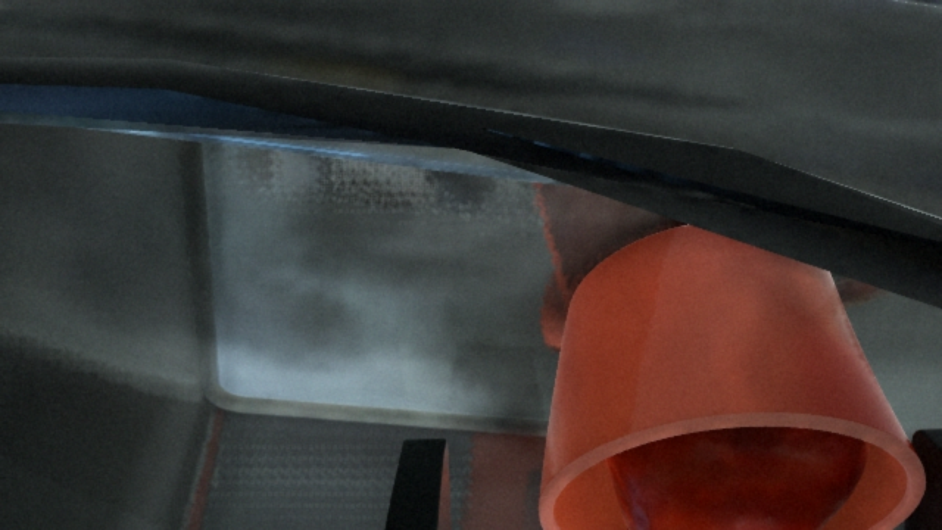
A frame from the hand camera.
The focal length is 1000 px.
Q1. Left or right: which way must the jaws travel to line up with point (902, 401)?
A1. Right

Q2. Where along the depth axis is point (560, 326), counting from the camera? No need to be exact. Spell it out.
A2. Nineteen centimetres

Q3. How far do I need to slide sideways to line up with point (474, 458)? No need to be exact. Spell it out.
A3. Three centimetres to the left

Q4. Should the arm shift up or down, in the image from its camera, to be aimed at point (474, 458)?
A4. Down

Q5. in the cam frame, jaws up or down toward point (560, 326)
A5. Up

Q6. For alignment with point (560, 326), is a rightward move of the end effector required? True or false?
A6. False

